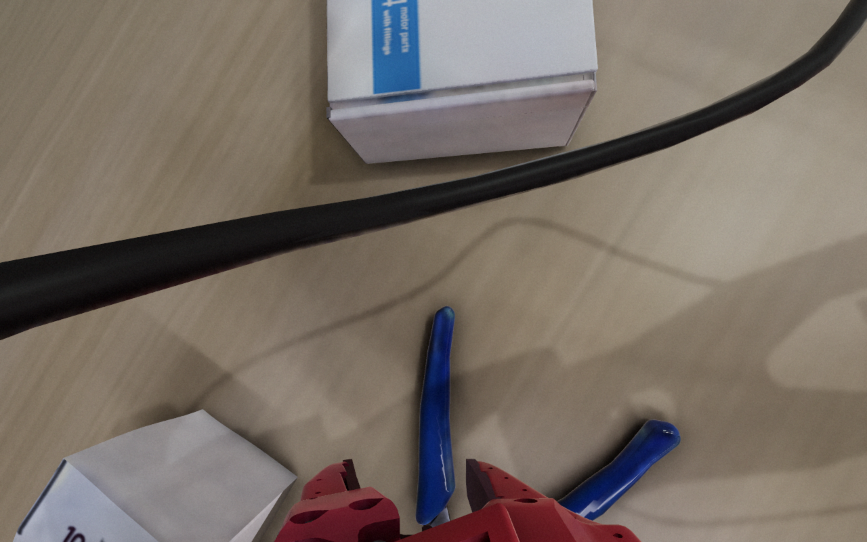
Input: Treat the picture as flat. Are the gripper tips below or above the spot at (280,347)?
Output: Below.
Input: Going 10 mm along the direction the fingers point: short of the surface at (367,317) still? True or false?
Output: True.
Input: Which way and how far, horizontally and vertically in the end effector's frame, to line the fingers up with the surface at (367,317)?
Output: Left by 31 mm, up by 56 mm.
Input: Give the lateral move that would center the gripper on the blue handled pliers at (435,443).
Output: Right by 1 mm.
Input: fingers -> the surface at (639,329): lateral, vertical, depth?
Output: Right by 86 mm, up by 52 mm, forward by 7 mm.
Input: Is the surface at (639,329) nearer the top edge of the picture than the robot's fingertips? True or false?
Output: True.
